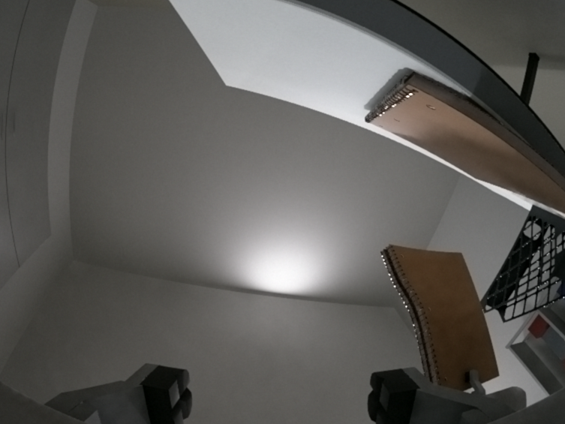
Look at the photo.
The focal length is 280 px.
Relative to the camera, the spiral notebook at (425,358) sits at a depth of 31cm.
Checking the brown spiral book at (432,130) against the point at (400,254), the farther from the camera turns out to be the point at (400,254).
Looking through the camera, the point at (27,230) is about 123cm away.
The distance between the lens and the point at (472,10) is 77cm.
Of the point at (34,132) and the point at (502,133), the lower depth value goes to the point at (502,133).
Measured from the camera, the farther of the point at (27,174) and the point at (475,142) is the point at (27,174).
